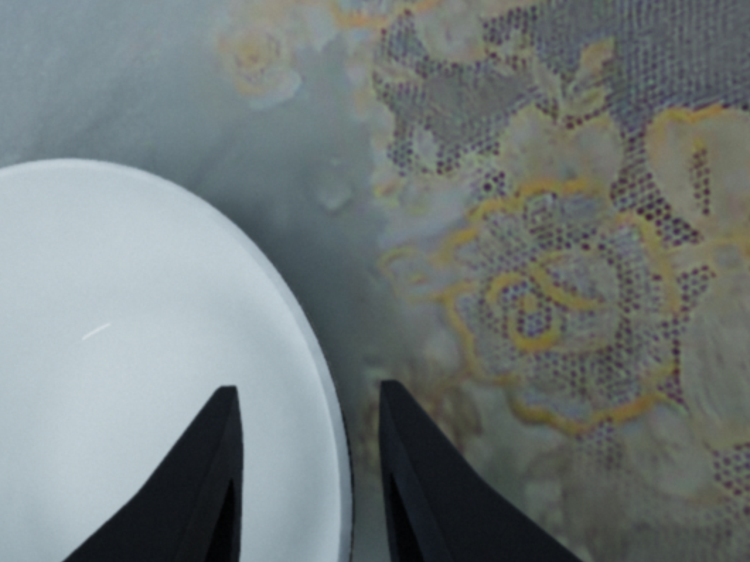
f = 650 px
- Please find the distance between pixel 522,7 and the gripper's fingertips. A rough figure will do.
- 13 cm
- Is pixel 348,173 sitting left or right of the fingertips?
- right
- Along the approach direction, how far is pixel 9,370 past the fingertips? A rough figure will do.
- 6 cm
